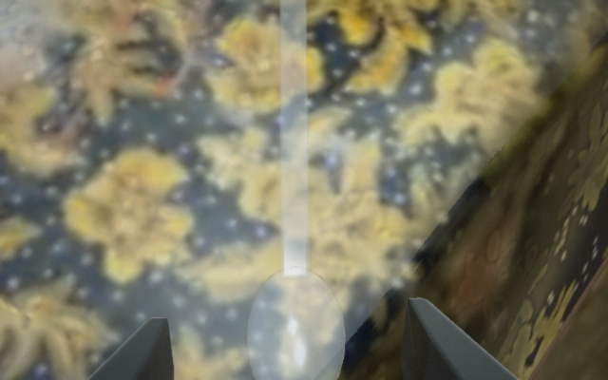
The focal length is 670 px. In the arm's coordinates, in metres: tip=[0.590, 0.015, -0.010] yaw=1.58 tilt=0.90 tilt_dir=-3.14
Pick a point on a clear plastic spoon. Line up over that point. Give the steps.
Clear plastic spoon: at (280, 323)
Going straight down, the gripper lands at: (286, 357)
Offset right in the image ≈ -0.001 m
Offset up in the image ≈ 0.008 m
Image right, in the arm's axes = (cos(yaw), sin(yaw)) = (cos(1.58), sin(1.58)) = (-0.009, 1.000)
Image up, in the arm's axes = (-sin(yaw), cos(yaw)) = (-1.000, -0.009)
Move = offset right * image right + offset up * image up = -0.001 * (-0.009, 1.000) + 0.008 * (-1.000, -0.009) = (-0.008, -0.001) m
Target = tip + move = (0.590, 0.015) + (-0.008, -0.001) = (0.582, 0.014) m
Length of the move = sqrt((-0.008)^2 + (-0.001)^2) = 0.008 m
Lined up before the move (within 0.02 m)? 0.008 < 0.02, so yes
